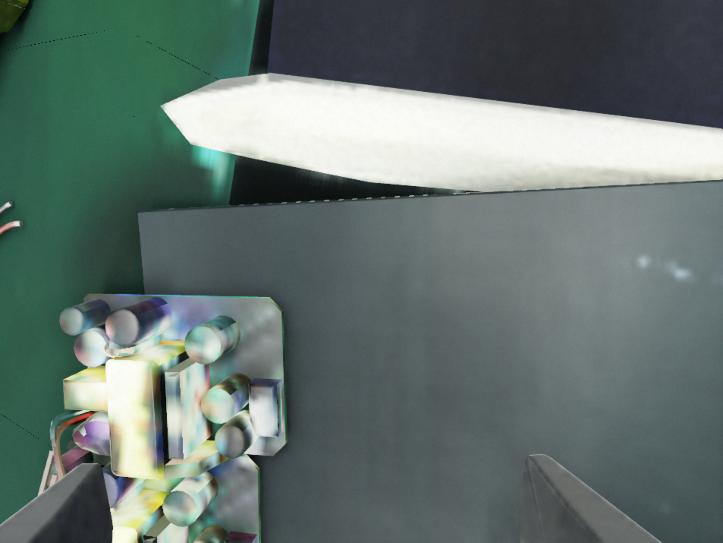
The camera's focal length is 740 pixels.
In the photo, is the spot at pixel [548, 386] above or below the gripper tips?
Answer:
In the photo, the spot at pixel [548, 386] is above the gripper tips.
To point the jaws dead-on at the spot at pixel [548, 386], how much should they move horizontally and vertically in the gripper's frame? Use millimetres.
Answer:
The gripper should go 47 mm right and 11 mm down.
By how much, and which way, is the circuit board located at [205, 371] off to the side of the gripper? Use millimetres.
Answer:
Approximately 25 mm left.
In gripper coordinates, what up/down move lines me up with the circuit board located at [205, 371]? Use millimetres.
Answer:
You'd move 15 mm down.
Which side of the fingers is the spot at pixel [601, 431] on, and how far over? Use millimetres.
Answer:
For the spot at pixel [601, 431]: 57 mm right.
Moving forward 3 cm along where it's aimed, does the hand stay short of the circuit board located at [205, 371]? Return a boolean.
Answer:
true
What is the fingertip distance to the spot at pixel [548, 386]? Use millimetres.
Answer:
Something like 62 mm.
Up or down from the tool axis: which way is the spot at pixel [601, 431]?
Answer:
In the tool frame, the vertical direction toward the spot at pixel [601, 431] is down.
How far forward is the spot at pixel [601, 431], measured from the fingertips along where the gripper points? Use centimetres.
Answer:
Still 3.4 cm.
